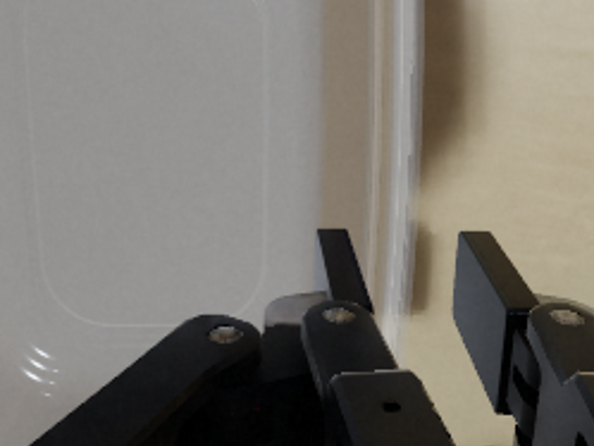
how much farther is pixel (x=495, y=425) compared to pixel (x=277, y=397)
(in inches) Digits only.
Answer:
7.0
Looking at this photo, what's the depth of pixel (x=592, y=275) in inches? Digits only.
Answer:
11.0
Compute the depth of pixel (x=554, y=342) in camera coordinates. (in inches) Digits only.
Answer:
4.8
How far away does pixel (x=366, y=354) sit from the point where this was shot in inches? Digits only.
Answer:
4.6
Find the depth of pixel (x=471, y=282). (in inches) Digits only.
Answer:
6.3
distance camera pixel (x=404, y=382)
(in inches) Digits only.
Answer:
4.1
